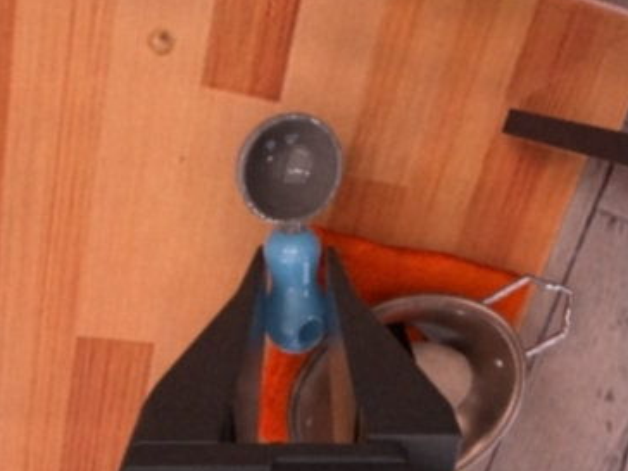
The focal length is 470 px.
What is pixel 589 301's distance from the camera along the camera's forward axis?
211mm

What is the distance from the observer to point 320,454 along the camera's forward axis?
99 mm

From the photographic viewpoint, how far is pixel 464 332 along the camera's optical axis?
0.212 meters

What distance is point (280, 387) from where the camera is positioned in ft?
0.709

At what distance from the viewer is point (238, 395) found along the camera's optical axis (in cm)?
11.8

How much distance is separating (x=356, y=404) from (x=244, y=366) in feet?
0.102

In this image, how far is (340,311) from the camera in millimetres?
139

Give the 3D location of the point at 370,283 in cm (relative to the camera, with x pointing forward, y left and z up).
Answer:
(20.8, -2.4, -2.0)

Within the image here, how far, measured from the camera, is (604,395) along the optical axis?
200 mm

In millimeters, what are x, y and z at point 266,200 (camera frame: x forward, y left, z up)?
(155, 16, 12)

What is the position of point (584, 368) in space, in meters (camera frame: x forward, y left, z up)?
(0.210, -0.115, -0.056)

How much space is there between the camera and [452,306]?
0.185 m

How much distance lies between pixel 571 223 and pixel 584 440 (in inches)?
3.67

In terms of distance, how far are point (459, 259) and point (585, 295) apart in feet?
0.183

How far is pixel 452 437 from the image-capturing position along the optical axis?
0.104 meters
